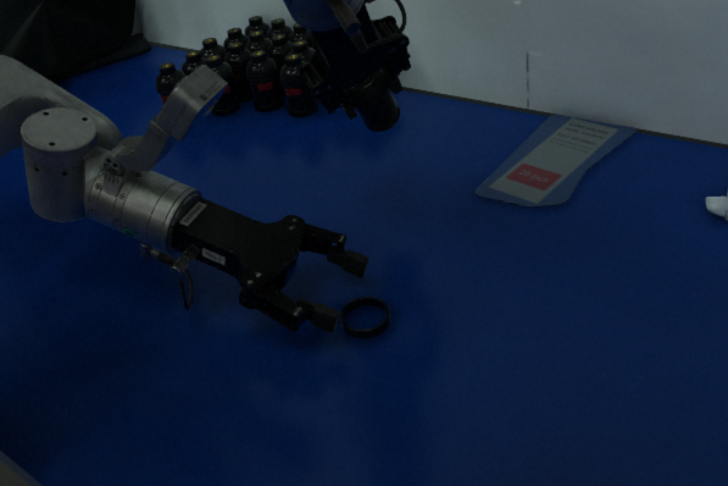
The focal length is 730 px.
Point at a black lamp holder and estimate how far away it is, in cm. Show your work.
Position in the image: (267, 84)
Opposite edges: (256, 51), (271, 111)
Size in the image = √((271 - 256)² + (111 - 51)²) = 62 px
Real size ≈ 7.6 cm
Depth = focal length × real size / size in the image = 730 × 7.6 / 62 = 89.5 cm
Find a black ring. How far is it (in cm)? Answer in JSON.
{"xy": [354, 303], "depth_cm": 59.4}
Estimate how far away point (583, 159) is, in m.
0.731
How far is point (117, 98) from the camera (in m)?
1.036
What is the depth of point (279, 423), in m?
0.511
